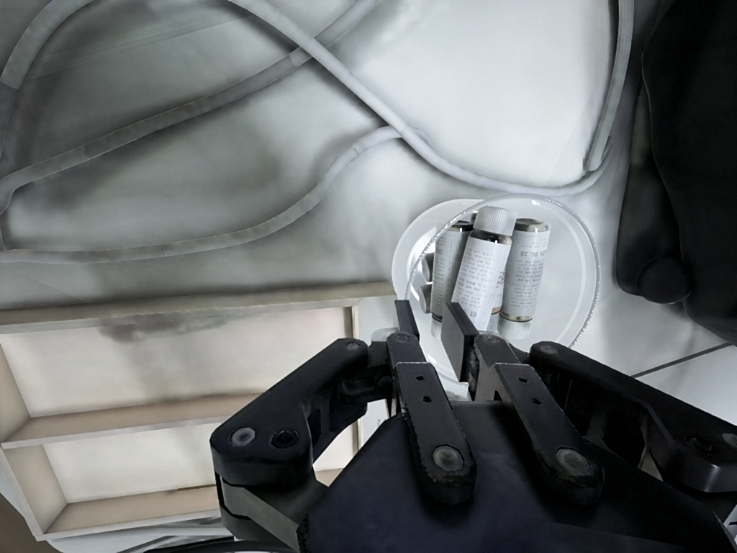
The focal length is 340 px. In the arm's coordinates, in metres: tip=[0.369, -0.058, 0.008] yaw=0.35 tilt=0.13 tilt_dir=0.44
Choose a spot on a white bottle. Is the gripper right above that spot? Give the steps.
White bottle: pixel (473, 277)
Going straight down, the gripper lands at: (392, 270)
Offset right in the picture ≈ 0.033 m
Offset up in the picture ≈ 0.015 m, ignoring height (the point only appears below the landing spot because of the viewpoint)
Picture right, in the arm's axes = (cos(yaw), sin(yaw)) = (cos(0.35), sin(0.35)) = (0.939, 0.343)
Picture up, in the arm's axes = (-sin(yaw), cos(yaw)) = (-0.343, 0.939)
Move = offset right × picture right + offset up × picture up = 0.033 × (0.939, 0.343) + 0.015 × (-0.343, 0.939) = (0.026, 0.025) m
Target = tip + move = (0.369, -0.058) + (0.026, 0.025) = (0.395, -0.033) m
Length of the move = √(0.026² + 0.025²) = 0.036 m
Lined up (within 0.02 m)? 0.036 ≥ 0.02, so no
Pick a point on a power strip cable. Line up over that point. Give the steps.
Power strip cable: pixel (287, 65)
Going straight down, the gripper lands at: (392, 270)
Offset right in the picture ≈ -0.068 m
Offset up in the picture ≈ 0.126 m
Picture right, in the arm's axes = (cos(yaw), sin(yaw)) = (cos(0.35), sin(0.35)) = (0.939, 0.343)
Picture up, in the arm's axes = (-sin(yaw), cos(yaw)) = (-0.343, 0.939)
Move = offset right × picture right + offset up × picture up = -0.068 × (0.939, 0.343) + 0.126 × (-0.343, 0.939) = (-0.107, 0.095) m
Target = tip + move = (0.369, -0.058) + (-0.107, 0.095) = (0.262, 0.037) m
Length of the move = √((-0.107)² + 0.095²) = 0.143 m
Lined up before moving (within 0.02 m)? 0.143 ≥ 0.02, so no
